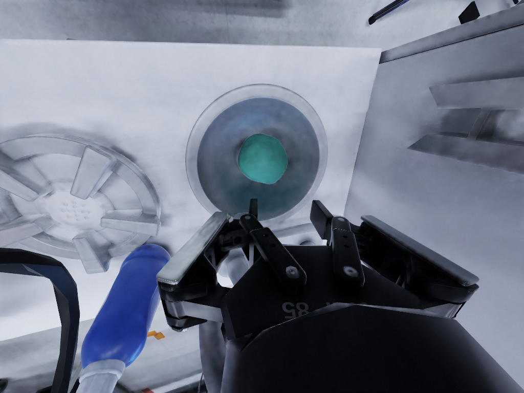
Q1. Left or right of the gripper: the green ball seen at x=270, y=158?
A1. left

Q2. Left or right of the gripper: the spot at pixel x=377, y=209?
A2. right

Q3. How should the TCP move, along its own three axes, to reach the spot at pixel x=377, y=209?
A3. right by 4.5 inches / down by 0.6 inches / forward by 0.8 inches

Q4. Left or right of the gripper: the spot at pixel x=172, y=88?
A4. left

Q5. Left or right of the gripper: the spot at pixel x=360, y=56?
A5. right

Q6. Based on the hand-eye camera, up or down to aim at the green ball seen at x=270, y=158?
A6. up

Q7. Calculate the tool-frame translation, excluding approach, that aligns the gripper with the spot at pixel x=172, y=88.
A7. left by 3.8 inches / up by 4.1 inches

